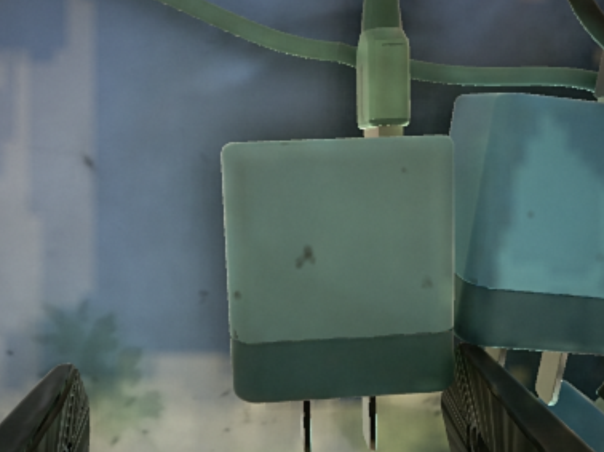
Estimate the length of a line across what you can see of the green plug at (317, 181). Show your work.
Real size: about 3.8 cm
Edges: (222, 186), (453, 174)
Size in pixels = sqrt((453 - 222)^2 + (186 - 174)^2) = 231 px
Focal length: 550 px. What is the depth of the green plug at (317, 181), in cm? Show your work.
Distance = focal length * real size / size in pixels = 550 * 3.8 / 231 = 9.0 cm
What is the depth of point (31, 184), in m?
0.112
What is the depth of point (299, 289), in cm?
9.1
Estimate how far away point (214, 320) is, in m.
0.121
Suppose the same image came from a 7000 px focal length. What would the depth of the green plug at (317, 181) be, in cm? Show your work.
Distance = focal length * real size / size in pixels = 7000 * 3.8 / 231 = 115.2 cm
